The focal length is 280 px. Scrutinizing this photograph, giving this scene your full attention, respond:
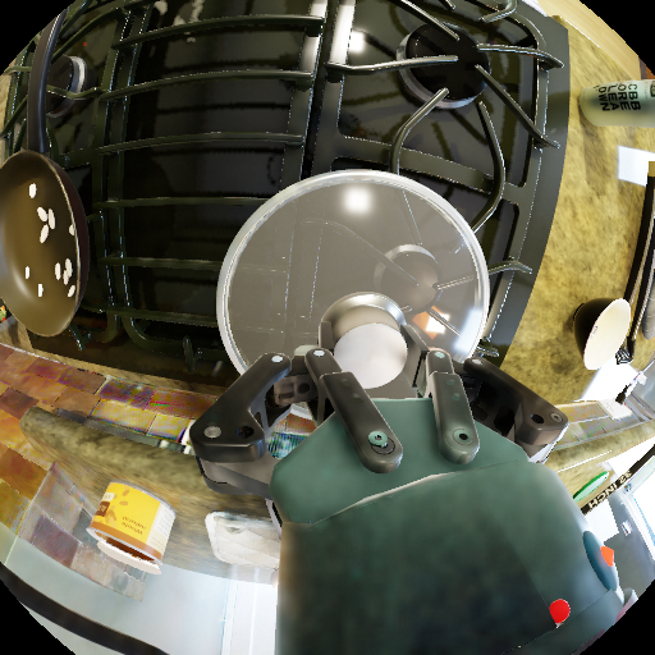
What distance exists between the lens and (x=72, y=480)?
226 millimetres

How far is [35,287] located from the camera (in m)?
0.214

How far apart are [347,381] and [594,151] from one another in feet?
1.456

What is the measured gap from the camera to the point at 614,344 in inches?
11.11

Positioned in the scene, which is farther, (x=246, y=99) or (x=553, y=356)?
(x=553, y=356)

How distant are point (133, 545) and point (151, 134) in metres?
0.397

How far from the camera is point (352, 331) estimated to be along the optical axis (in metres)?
0.143

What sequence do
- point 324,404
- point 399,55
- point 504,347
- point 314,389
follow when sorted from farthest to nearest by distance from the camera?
point 504,347, point 399,55, point 314,389, point 324,404

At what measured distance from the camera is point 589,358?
302 millimetres

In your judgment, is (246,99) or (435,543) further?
(246,99)

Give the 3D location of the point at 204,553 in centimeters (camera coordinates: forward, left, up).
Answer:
(31.1, 19.0, -34.7)

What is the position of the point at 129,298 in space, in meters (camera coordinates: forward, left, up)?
(0.265, 0.222, 0.032)

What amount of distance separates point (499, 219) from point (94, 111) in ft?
1.587

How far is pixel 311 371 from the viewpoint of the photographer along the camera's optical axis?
11.4 cm

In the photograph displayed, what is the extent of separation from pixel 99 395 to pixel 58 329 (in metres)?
0.158

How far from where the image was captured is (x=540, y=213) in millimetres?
253

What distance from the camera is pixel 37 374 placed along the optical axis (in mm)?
304
